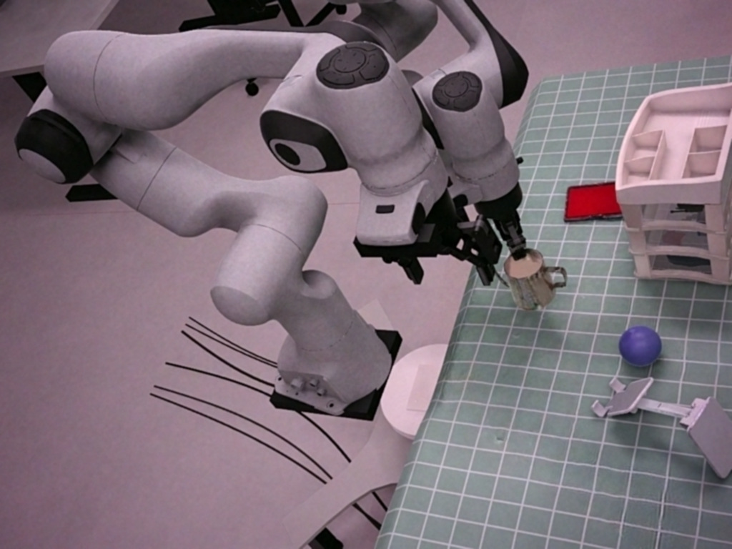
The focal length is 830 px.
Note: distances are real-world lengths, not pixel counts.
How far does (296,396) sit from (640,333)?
0.596 meters

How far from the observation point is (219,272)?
118.4cm

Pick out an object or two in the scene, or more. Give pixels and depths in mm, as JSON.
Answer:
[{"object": "metal pitcher", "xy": [526, 281], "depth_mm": 1308}, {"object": "phone stand", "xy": [699, 424], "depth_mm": 1105}, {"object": "purple ball", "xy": [640, 349], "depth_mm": 1252}]

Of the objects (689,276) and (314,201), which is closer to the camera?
(314,201)

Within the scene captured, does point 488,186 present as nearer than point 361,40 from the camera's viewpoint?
No

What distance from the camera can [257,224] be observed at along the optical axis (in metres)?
1.210

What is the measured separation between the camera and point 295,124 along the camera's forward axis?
33.11 inches

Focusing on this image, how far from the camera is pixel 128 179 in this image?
1162 mm

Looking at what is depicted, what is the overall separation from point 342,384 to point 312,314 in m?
0.175

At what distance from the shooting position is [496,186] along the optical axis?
3.884 ft

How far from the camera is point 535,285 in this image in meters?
1.316

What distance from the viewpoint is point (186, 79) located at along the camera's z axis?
3.141ft

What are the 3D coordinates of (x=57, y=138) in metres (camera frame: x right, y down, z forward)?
(-0.386, -0.170, 1.039)

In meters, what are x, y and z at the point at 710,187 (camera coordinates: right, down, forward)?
(0.487, -0.123, 1.176)

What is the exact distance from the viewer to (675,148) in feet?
4.257

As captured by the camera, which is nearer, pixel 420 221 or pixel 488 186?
pixel 420 221

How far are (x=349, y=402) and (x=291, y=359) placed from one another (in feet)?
0.408

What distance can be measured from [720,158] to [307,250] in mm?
609
